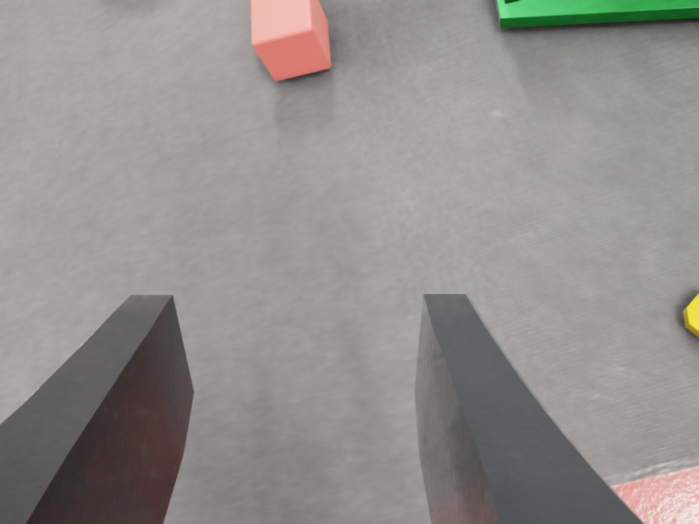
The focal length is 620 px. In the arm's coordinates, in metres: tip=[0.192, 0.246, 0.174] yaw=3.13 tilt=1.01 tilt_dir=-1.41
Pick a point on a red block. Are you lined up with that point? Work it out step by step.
Red block: pixel (280, 28)
Going straight down, the gripper lands at: (455, 439)
Gap right in the picture ≈ -0.078 m
Gap up in the picture ≈ 0.215 m
Picture right, in the arm's axes = (cos(yaw), sin(yaw)) = (cos(3.13), sin(3.13)) = (-1.000, 0.012)
Picture up, in the arm's axes = (-sin(yaw), cos(yaw)) = (-0.012, -1.000)
Move = gap right × picture right + gap up × picture up = -0.078 × (-1.000, 0.012) + 0.215 × (-0.012, -1.000) = (0.075, -0.216) m
New position = tip + move = (0.192, 0.246) + (0.075, -0.216) = (0.267, 0.030) m
Distance to move = √(0.075² + (-0.216)²) = 0.229 m
Lined up (within 0.02 m)? 0.229 ≥ 0.02, so no
